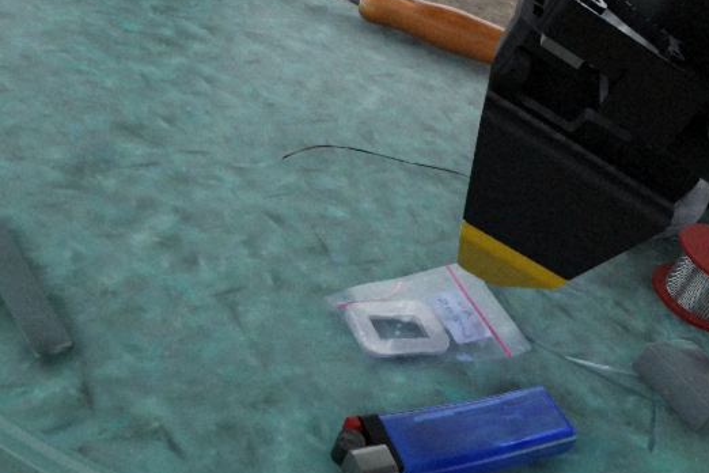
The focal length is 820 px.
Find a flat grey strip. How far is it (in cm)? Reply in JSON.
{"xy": [29, 314], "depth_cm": 23.5}
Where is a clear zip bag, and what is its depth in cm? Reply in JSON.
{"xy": [444, 330], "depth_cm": 29.4}
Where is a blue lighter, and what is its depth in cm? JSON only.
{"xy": [546, 432], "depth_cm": 26.3}
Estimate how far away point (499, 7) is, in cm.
200.5
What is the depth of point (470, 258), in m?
0.252
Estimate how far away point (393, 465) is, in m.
0.231
